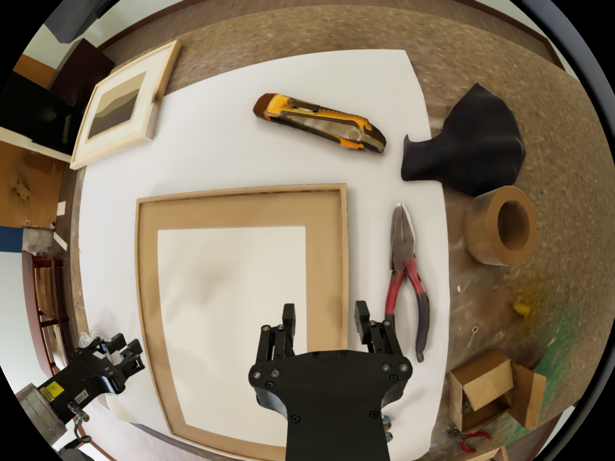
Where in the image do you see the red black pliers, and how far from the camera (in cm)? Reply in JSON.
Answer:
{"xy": [400, 246], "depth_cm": 21.9}

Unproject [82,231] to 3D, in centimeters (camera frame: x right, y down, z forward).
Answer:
(-42.2, 0.2, 28.9)

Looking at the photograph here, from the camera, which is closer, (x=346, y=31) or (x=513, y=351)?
(x=513, y=351)

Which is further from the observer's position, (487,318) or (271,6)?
(271,6)

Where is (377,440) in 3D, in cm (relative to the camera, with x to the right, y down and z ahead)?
(3.0, 8.9, 6.6)

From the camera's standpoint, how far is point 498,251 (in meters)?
0.173

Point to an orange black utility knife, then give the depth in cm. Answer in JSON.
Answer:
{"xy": [289, 114], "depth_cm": 23.2}

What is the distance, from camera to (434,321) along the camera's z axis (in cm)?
22.1

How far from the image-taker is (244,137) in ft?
0.849

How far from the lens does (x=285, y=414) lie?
9.6 centimetres

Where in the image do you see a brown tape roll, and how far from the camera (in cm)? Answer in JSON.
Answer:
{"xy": [519, 222], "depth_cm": 18.7}

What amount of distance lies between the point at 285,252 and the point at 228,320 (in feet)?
0.329

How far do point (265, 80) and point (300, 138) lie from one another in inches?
4.25

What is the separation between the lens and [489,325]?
0.693ft

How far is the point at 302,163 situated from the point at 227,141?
4.02 inches

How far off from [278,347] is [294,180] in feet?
0.570

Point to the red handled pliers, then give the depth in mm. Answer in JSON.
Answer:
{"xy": [454, 435], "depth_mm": 192}

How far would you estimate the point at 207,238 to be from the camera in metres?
0.241

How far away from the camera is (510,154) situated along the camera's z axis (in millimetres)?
210

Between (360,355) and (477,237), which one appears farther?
(477,237)

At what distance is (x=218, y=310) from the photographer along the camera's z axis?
23.4 centimetres

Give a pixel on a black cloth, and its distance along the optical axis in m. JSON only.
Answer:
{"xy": [473, 150], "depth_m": 0.211}
